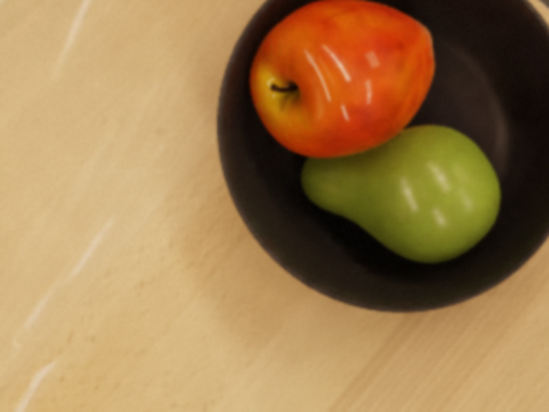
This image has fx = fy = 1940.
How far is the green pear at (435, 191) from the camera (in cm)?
94.5
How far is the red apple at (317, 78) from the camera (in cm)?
92.7
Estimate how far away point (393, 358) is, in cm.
95.5
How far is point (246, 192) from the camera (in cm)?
91.9
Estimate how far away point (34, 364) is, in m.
0.953
